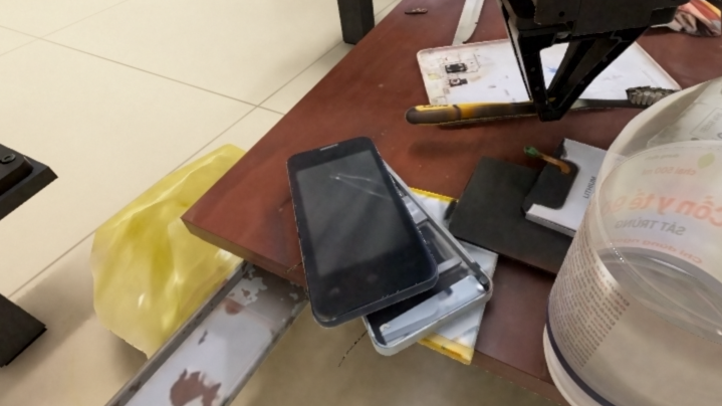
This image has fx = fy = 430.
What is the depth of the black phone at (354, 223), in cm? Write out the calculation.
True span ≈ 6.1 cm
Edges: (300, 246), (405, 203)
Span in the image = √((405 − 300)² + (246 − 203)²) = 113 px
Distance from the camera = focal length × true span / span in the image = 430 × 6.1 / 113 = 23.2 cm
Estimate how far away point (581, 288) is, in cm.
13.1
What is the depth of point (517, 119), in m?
0.313
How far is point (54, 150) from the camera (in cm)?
58.1
